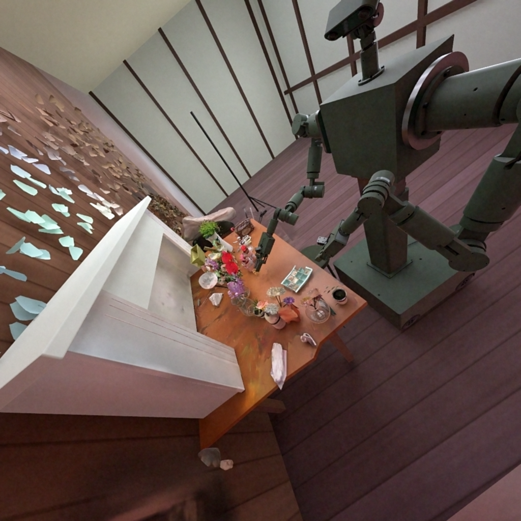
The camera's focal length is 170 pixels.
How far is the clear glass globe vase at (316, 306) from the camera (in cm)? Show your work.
Actual size: about 13.2 cm
Endpoints: (307, 292), (325, 321)
Size in pixels = sqrt((325 - 307)^2 + (321 - 292)^2) = 34 px
Depth = focal length * actual size / size in pixels = 170 * 13.2 / 34 = 66.0 cm
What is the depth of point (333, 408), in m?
1.09
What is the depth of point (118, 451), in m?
0.52
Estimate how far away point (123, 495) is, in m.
0.47
